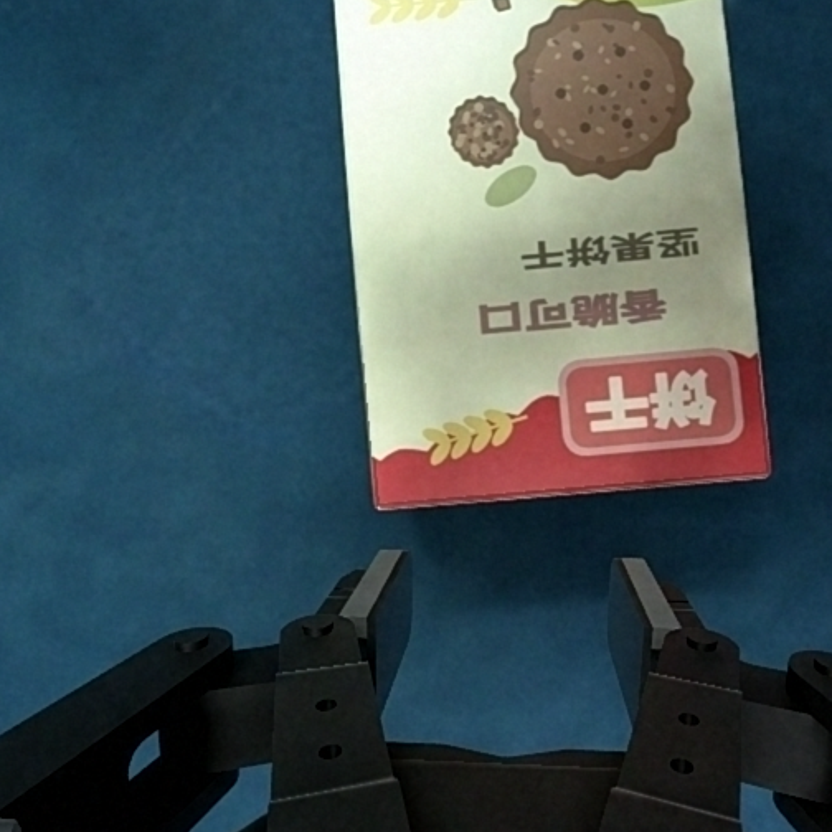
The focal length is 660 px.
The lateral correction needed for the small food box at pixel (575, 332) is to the right.
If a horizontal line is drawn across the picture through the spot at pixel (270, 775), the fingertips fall above it.
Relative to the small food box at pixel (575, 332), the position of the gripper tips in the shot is lower.
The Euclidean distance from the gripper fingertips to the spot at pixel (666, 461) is 5.2 cm.
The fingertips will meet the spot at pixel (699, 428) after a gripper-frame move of 4.7 cm to the right, 3.6 cm up and 2.2 cm forward.
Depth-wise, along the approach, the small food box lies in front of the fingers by 2.7 cm.
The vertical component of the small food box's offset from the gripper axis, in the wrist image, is 6.0 cm up.
